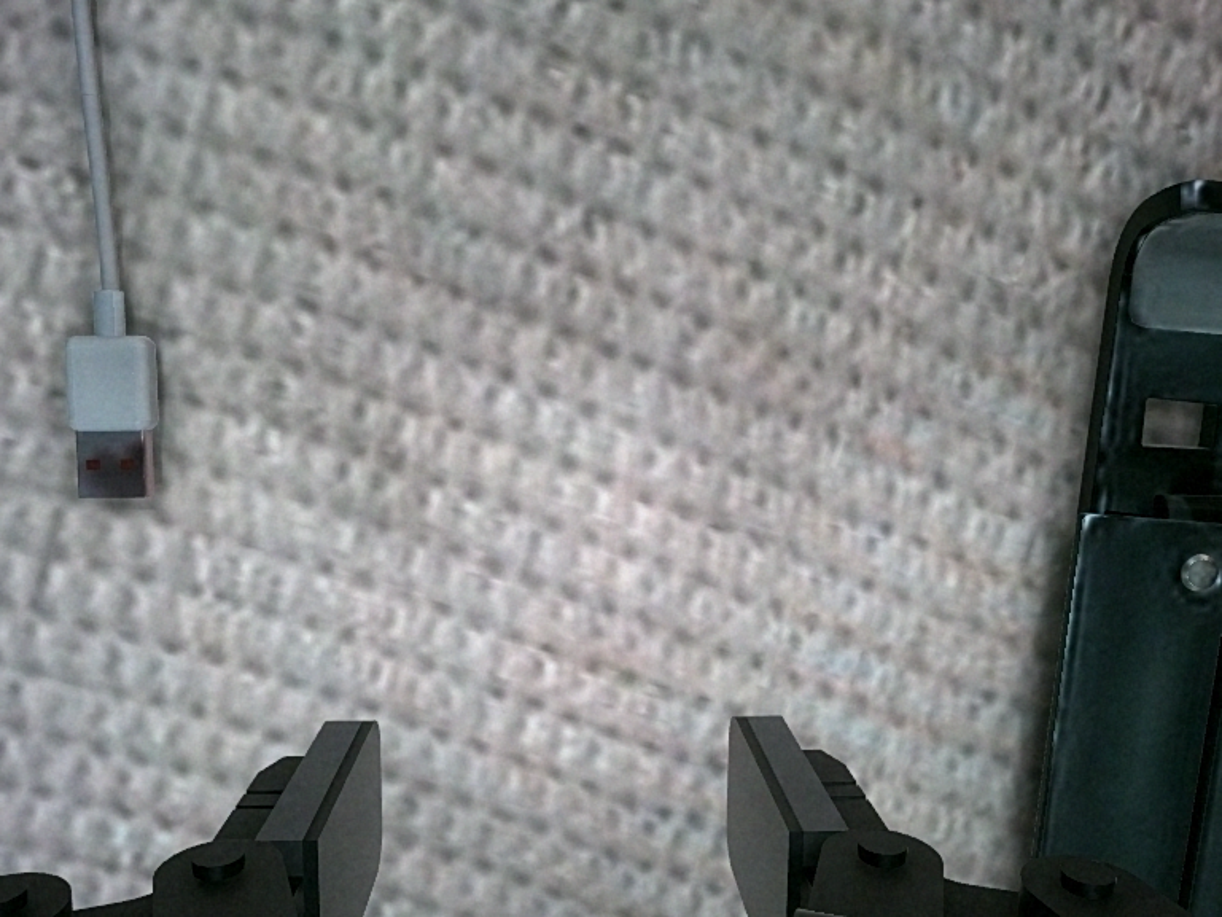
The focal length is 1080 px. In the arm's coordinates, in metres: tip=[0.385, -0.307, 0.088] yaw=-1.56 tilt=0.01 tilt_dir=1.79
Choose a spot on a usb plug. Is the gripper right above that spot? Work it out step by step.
Usb plug: at (104, 448)
Spot straight below the gripper: (558, 655)
Gap right in the picture ≈ -0.082 m
Gap up in the picture ≈ 0.041 m
Picture right, in the arm's axes = (cos(yaw), sin(yaw)) = (cos(-1.56), sin(-1.56)) = (0.011, -1.000)
Picture up, in the arm's axes = (-sin(yaw), cos(yaw)) = (1.000, 0.011)
Move = gap right × picture right + gap up × picture up = -0.082 × (0.011, -1.000) + 0.041 × (1.000, 0.011) = (0.040, 0.082) m
New position = tip + move = (0.385, -0.307) + (0.040, 0.082) = (0.425, -0.225) m
Distance to move = √(0.040² + 0.082²) = 0.091 m
Lined up (within 0.02 m)? 0.091 ≥ 0.02, so no
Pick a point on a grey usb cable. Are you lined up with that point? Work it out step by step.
Grey usb cable: at (93, 104)
Spot straight below the gripper: (558, 655)
Gap right in the picture ≈ -0.081 m
Gap up in the picture ≈ 0.101 m
Picture right, in the arm's axes = (cos(yaw), sin(yaw)) = (cos(-1.56), sin(-1.56)) = (0.011, -1.000)
Picture up, in the arm's axes = (-sin(yaw), cos(yaw)) = (1.000, 0.011)
Move = gap right × picture right + gap up × picture up = -0.081 × (0.011, -1.000) + 0.101 × (1.000, 0.011) = (0.100, 0.082) m
New position = tip + move = (0.385, -0.307) + (0.100, 0.082) = (0.485, -0.225) m
Distance to move = √(0.100² + 0.082²) = 0.129 m
Lined up (within 0.02 m)? 0.129 ≥ 0.02, so no
